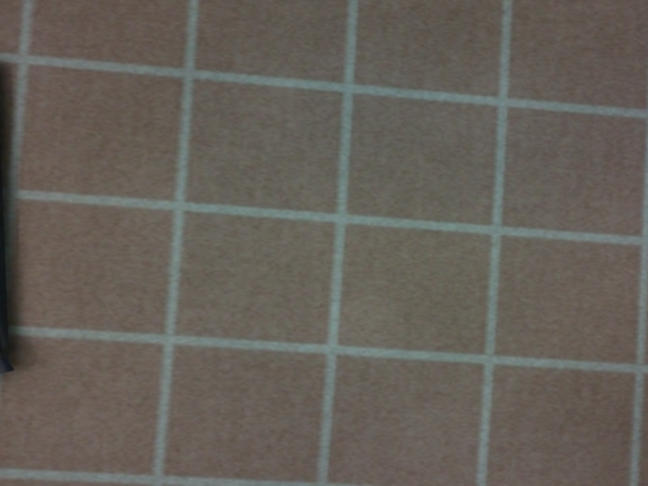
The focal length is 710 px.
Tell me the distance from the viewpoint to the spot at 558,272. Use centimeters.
21.2
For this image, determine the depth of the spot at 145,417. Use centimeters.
20.2
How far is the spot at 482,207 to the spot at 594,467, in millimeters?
84
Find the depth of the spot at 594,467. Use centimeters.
21.0
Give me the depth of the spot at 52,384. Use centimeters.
20.1
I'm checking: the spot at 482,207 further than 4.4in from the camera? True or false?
True
